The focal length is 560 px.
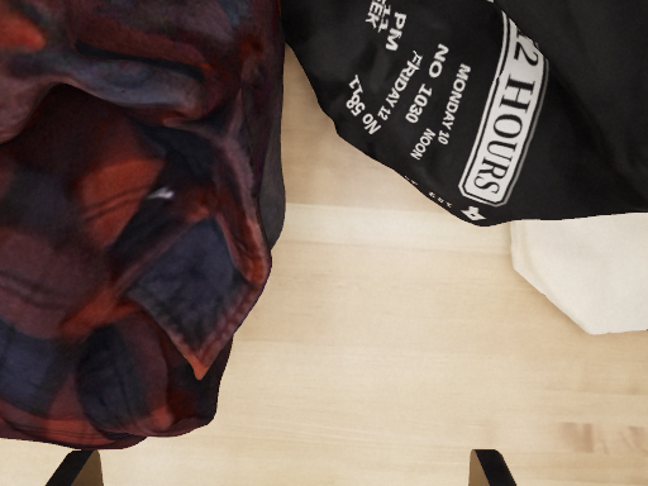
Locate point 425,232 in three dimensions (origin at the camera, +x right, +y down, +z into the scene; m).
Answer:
(0.072, -0.008, 0.392)

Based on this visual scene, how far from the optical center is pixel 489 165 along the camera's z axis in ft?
0.952

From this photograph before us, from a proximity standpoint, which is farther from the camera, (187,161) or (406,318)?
(406,318)

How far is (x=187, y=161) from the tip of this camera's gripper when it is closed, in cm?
15.4

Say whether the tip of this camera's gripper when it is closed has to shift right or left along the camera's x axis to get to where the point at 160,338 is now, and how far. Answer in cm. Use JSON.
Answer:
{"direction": "left", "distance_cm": 7.2}

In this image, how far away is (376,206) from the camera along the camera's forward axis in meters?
0.388

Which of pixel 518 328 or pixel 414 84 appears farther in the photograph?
pixel 518 328

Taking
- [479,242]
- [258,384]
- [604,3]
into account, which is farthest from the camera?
[258,384]

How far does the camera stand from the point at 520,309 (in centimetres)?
40.7

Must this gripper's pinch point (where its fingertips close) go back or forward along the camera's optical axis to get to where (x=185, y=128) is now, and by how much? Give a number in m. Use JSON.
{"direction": "forward", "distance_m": 0.090}

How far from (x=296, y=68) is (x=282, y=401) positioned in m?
0.244

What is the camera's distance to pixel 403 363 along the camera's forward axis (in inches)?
16.47

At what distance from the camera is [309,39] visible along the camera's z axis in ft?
0.974

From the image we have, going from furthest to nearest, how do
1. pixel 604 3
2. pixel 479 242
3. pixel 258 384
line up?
1. pixel 258 384
2. pixel 479 242
3. pixel 604 3

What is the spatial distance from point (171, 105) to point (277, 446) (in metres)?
0.310

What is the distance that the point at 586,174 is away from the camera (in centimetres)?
27.3

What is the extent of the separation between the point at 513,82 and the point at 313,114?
139mm

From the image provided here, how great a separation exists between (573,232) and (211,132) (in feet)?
0.857

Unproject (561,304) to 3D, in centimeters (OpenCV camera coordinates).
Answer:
(16.8, 4.3, 39.5)

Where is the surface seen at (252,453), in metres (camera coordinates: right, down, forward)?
(-0.056, 0.166, 0.439)

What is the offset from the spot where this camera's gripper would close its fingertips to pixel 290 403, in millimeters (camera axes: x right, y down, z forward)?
(-17, 69, 284)

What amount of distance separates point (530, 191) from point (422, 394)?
19.7 centimetres

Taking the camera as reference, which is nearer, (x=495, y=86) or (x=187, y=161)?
(x=187, y=161)

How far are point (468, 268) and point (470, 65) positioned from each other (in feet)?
0.532

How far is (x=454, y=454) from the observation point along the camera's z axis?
1.439ft

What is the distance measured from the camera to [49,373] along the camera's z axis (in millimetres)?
249

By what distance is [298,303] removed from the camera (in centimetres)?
40.6
